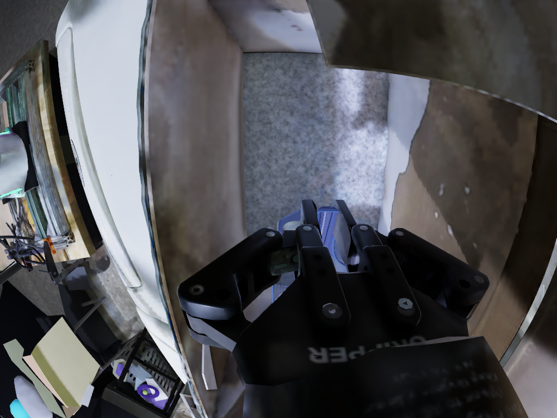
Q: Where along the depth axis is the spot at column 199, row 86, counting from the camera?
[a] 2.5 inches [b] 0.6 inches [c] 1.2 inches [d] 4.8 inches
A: d
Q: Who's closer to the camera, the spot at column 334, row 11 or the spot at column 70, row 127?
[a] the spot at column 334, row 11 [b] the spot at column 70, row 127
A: a
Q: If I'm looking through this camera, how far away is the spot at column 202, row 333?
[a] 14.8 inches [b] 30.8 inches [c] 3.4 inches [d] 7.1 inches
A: c
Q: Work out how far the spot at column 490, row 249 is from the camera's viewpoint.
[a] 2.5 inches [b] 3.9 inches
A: b
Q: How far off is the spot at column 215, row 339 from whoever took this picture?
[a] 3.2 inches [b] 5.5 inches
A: a
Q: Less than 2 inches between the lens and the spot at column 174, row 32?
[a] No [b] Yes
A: a
